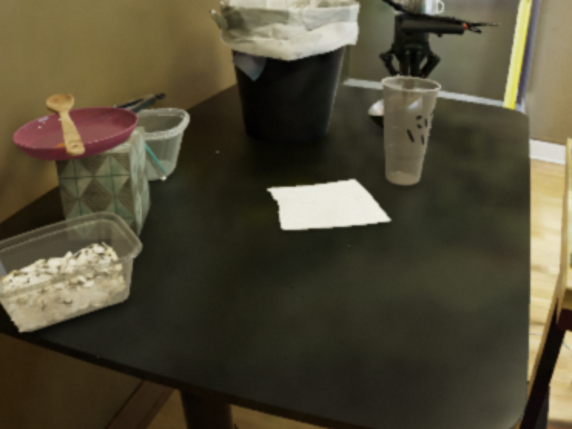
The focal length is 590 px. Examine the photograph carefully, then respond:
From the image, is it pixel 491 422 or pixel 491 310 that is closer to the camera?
pixel 491 422

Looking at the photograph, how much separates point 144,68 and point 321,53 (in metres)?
0.41

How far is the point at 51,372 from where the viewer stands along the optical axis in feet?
3.56

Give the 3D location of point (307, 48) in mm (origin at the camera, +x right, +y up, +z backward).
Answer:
(34, 299, -1045)

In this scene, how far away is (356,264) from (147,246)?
0.29 metres

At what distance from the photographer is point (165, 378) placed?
579 mm

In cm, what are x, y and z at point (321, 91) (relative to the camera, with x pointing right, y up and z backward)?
(6.6, 24.0, -114.4)

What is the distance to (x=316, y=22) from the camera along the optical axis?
1037 millimetres

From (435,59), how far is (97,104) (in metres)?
0.70

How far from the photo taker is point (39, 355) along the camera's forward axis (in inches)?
41.23

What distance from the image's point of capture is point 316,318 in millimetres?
663

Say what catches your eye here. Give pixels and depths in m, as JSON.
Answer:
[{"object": "wooden spoon", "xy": [73, 141], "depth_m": 0.734}, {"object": "white paper napkin", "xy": [312, 210], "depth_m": 0.908}, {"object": "frosted plastic cup", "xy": [407, 113], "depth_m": 0.924}, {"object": "trash bin", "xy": [296, 65], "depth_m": 1.090}]

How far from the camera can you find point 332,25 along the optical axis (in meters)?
1.05

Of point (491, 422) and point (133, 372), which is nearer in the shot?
point (491, 422)

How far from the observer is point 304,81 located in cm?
111.1

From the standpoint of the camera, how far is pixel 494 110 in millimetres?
1456

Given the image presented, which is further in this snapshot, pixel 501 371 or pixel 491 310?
pixel 491 310

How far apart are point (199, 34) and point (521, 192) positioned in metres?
0.88
